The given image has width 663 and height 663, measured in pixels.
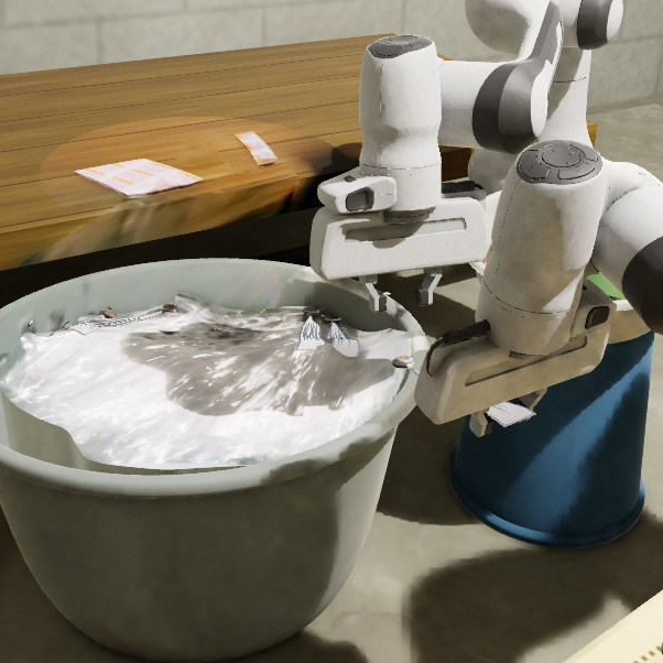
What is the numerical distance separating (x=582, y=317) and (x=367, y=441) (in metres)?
0.296

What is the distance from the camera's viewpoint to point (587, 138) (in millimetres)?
1612

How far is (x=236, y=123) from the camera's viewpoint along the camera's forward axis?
6.168ft

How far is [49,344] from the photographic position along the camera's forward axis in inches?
53.05

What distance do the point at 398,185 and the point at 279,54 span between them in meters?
1.289

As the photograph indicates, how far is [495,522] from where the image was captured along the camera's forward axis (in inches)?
58.37

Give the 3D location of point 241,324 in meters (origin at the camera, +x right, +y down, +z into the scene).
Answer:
(-0.128, -0.013, 1.525)

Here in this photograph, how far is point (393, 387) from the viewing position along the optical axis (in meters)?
1.275

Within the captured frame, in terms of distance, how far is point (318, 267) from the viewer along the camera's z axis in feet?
3.669

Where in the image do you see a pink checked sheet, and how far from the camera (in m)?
(140, 173), 1.638 m

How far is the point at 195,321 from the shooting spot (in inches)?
58.77

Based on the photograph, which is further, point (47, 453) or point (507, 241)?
point (47, 453)

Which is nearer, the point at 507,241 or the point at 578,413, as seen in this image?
the point at 507,241

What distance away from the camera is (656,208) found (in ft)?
2.855

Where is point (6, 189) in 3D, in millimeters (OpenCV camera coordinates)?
(-488, -214, 1582)

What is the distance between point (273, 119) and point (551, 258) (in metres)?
1.129

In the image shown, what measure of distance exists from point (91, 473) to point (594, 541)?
2.369ft

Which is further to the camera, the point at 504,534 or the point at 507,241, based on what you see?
the point at 504,534
